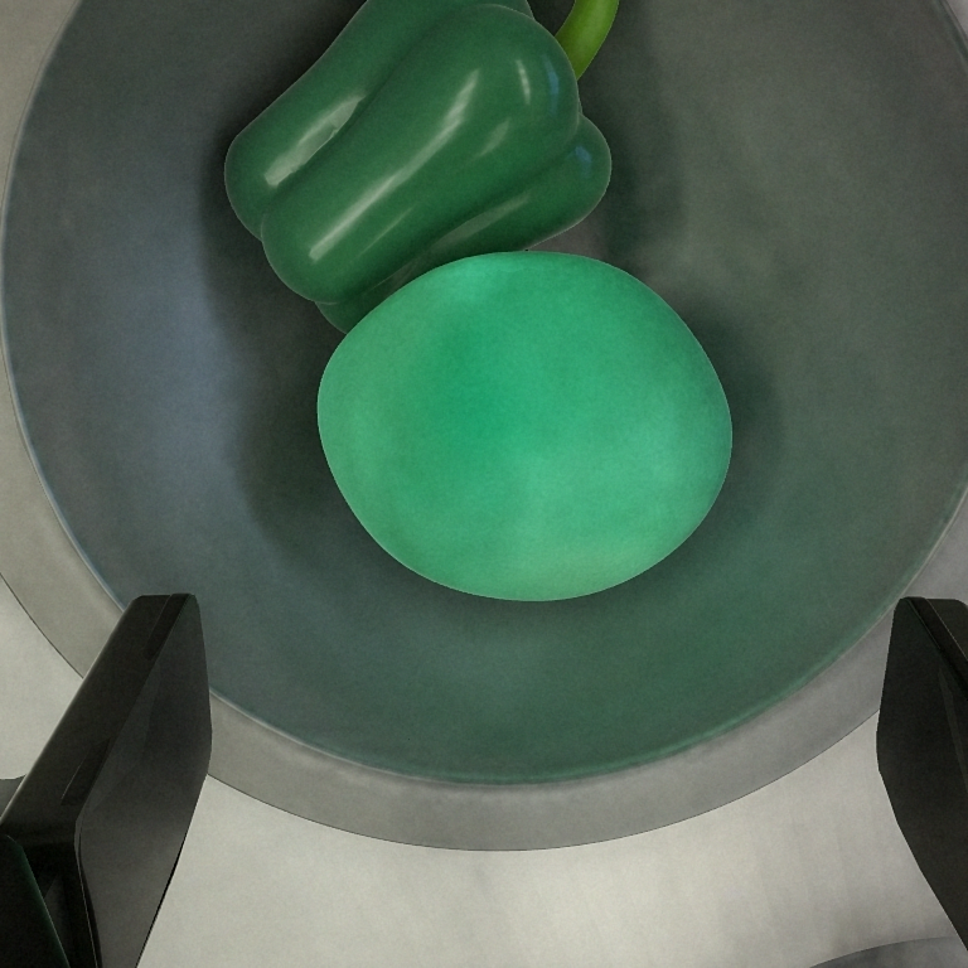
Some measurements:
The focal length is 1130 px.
What's the planar correction from the current tool axis to the surface at (x=957, y=316)?
=> The planar move that aligns the end effector with the surface at (x=957, y=316) is 6.8 cm to the right and 2.1 cm up.
What is the depth gap between the gripper fingertips and the surface at (x=816, y=95), along the approach direction only?
=> The surface at (x=816, y=95) lies ahead of the gripper tips, along the gripper axis, by 8.6 cm.
lateral/vertical alignment correction for the surface at (x=335, y=264)
=> Getting the TCP in line with the surface at (x=335, y=264) takes 3.0 cm to the left and 2.9 cm up.
For the surface at (x=816, y=95), give the up-or-down offset from the gripper's boresight in the wrist image.
=> In the wrist view, the vertical jog that puts the tool tip in line with the surface at (x=816, y=95) is 5.2 cm up.
How far is the surface at (x=335, y=264) beyond where the jaws currently end, along the gripper axis?
=> The forward offset of the surface at (x=335, y=264) from the gripper's fingertips along the tool axis is 6.2 cm.
left or right for the surface at (x=816, y=95)
=> The lateral correction needed for the surface at (x=816, y=95) is to the right.
